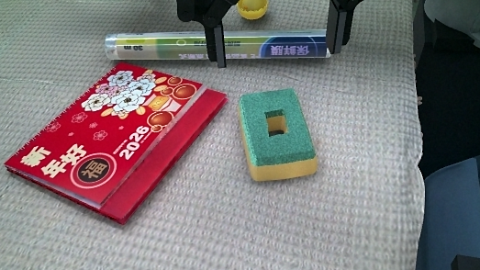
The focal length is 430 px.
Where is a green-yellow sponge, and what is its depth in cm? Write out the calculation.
Location: (280, 155)
Endpoints: (243, 140), (308, 129)
Size in the image = √((308 - 243)² + (140 - 129)²) = 66 px
Real size ≈ 6.9 cm
Distance from the camera = focal length · real size / size in the image = 430 · 6.9 / 66 = 45.0 cm
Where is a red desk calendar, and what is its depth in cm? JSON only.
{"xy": [83, 166], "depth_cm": 45.9}
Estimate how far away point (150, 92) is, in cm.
53.6
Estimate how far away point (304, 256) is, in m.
0.39
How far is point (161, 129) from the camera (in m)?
0.49
